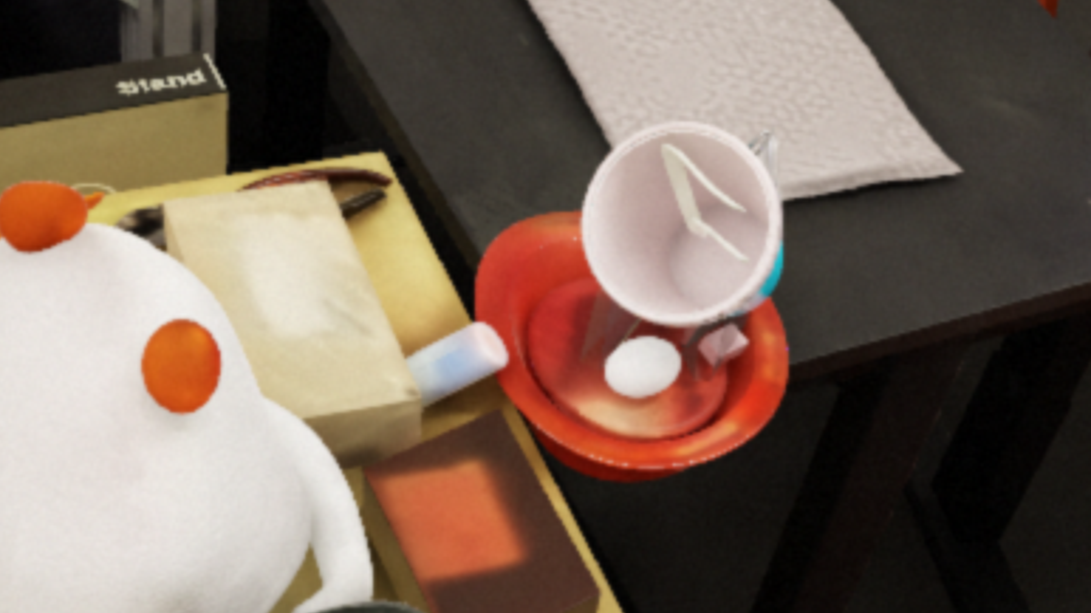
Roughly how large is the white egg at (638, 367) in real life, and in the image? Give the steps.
True size ≈ 4.1 cm
Endpoints: (605, 376), (680, 357)
Size in the image = √((680 − 605)² + (376 − 357)²) = 77 px
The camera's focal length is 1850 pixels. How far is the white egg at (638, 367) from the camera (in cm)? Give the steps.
Distance from the camera = focal length × true size ÷ size in the image = 1850 × 4.1 ÷ 77 = 98.5 cm
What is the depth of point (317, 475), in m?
0.809
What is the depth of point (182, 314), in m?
0.692
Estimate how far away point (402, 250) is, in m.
1.015
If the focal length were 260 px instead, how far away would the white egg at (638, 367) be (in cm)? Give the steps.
Distance from the camera = focal length × true size ÷ size in the image = 260 × 4.1 ÷ 77 = 13.8 cm
